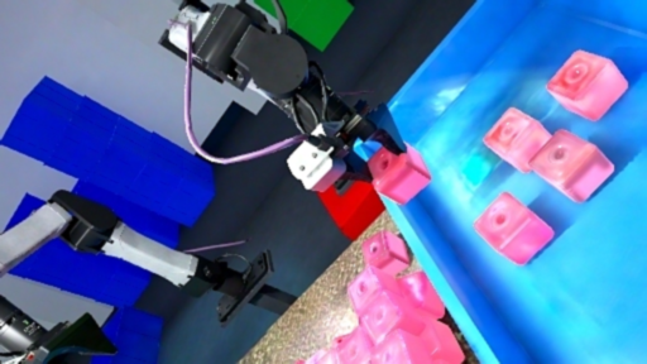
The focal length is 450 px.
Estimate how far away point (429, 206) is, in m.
0.704
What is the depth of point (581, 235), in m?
0.498
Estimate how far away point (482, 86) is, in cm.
73.7
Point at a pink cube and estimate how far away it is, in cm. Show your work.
Position in the image: (410, 172)
Opposite edges: (378, 149), (416, 193)
Apparent size = √((416 - 378)² + (193 - 149)²) = 58 px
Real size ≈ 7.5 cm
Distance = focal length × real size / apparent size = 450 × 7.5 / 58 = 58.2 cm
